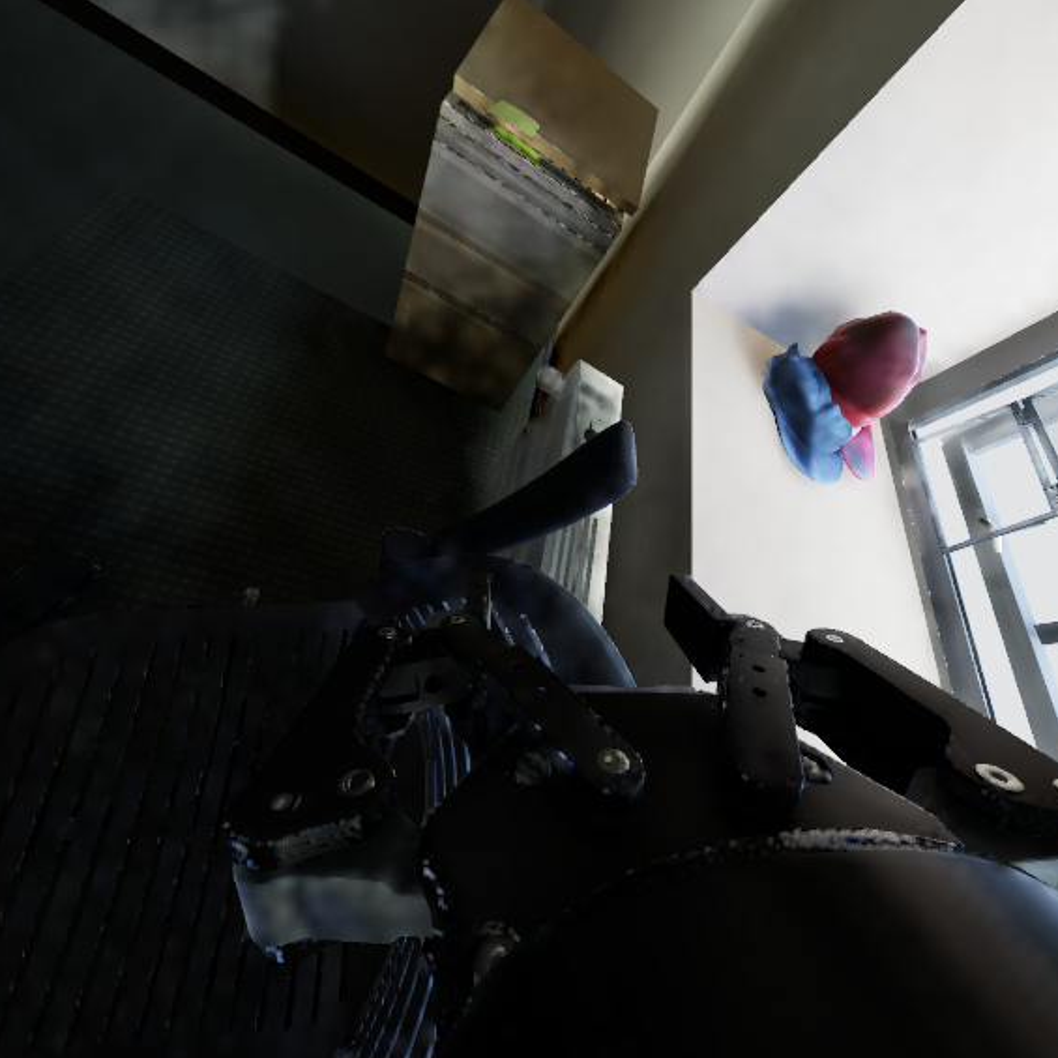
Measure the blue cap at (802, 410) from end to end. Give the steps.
Real span: about 23.5 cm
Opposite edges: (772, 356), (840, 477)
Apparent span = sqrt((840 - 772)^2 + (477 - 356)^2) = 139 px
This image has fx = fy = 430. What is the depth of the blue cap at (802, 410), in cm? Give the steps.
Distance from the camera = focal length * real span / apparent span = 430 * 23.5 / 139 = 72.7 cm
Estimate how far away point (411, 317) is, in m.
1.148
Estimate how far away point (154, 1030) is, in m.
0.401
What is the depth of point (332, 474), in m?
1.140
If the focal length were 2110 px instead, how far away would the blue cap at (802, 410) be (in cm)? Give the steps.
Distance from the camera = focal length * real span / apparent span = 2110 * 23.5 / 139 = 356.7 cm
